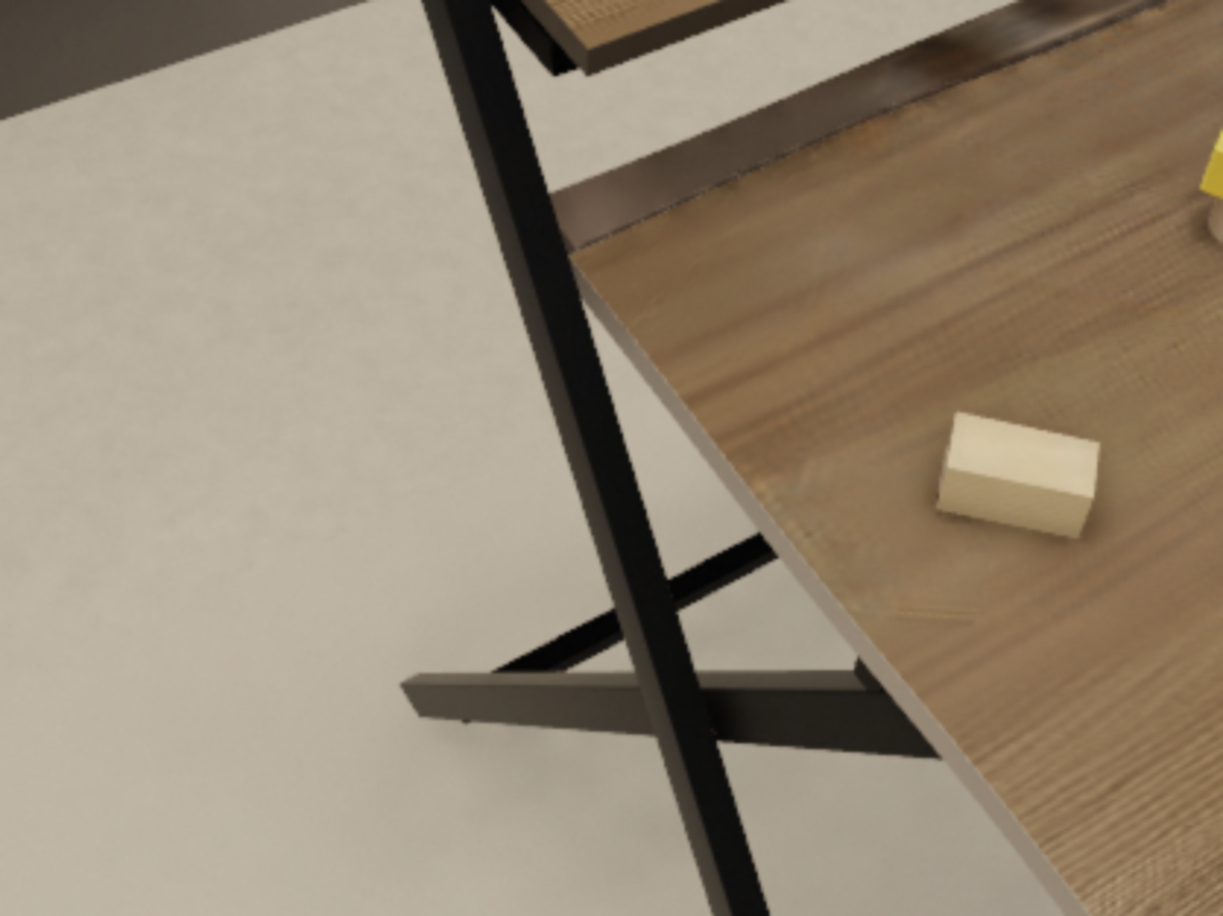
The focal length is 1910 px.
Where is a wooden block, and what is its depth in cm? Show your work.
Pixel: (987, 484)
Edge pixels: (942, 459), (1093, 492)
Size in the image = √((1093 − 942)² + (492 − 459)²) = 155 px
Physical size ≈ 6.2 cm
Depth = focal length × physical size ÷ size in the image = 1910 × 6.2 ÷ 155 = 76.4 cm
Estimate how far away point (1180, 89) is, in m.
0.986
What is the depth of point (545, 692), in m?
1.157
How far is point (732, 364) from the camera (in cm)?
82.6
